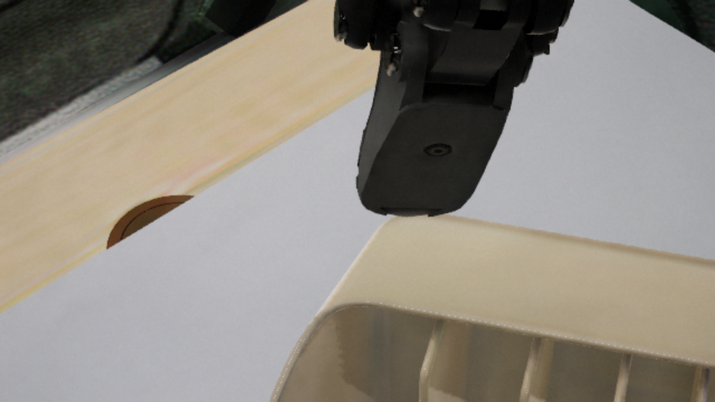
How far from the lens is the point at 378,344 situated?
1.666 ft

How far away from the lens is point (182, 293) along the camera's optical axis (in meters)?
0.614

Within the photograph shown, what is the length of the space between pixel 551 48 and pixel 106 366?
0.837 ft

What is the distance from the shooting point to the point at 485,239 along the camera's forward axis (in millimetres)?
452

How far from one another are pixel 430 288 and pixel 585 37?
31.4 cm

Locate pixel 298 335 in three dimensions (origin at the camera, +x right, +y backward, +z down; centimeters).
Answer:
(-2.2, -59.8, 5.1)

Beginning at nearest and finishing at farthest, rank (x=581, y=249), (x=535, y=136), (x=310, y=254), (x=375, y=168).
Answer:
(x=375, y=168)
(x=581, y=249)
(x=310, y=254)
(x=535, y=136)

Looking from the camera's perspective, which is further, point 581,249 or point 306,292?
point 306,292

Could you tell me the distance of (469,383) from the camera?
511 millimetres

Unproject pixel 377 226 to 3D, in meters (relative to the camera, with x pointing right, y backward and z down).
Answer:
(0.008, -0.637, 0.010)

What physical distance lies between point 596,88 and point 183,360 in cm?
22.6

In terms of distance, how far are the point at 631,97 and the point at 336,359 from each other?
10.59 inches

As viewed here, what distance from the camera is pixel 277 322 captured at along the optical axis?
603mm

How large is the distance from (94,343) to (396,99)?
1.185ft

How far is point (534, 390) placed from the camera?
43.1cm

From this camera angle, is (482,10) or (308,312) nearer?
(482,10)

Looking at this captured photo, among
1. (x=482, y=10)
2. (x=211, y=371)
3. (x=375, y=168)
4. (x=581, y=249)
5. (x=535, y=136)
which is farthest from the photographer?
(x=535, y=136)

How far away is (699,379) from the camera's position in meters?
0.416

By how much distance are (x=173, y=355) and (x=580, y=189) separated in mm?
182

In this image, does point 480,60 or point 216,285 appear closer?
point 480,60

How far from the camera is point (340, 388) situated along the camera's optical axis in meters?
0.479

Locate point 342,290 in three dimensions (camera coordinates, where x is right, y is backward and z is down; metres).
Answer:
(-0.004, -0.435, 0.025)

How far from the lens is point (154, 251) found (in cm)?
63.0
